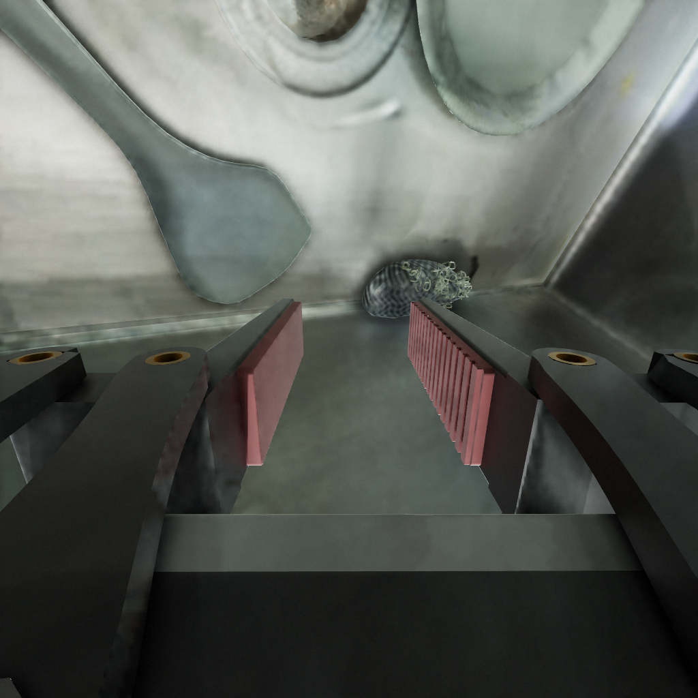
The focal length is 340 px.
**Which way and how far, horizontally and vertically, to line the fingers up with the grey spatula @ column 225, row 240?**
Translate 8 cm left and 3 cm up.

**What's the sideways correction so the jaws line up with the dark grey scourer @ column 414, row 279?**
From here, 5 cm right.

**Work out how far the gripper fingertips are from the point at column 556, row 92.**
The fingertips are 27 cm from the point at column 556, row 92.

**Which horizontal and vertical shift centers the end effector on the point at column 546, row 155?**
Go 18 cm right and 10 cm up.

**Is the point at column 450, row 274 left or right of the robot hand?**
Confirmed: right.

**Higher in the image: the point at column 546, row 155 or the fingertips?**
The point at column 546, row 155 is higher in the image.

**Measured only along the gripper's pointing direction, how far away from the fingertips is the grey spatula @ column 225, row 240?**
About 11 cm along the axis.

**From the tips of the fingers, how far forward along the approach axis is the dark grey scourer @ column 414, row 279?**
17 cm more.

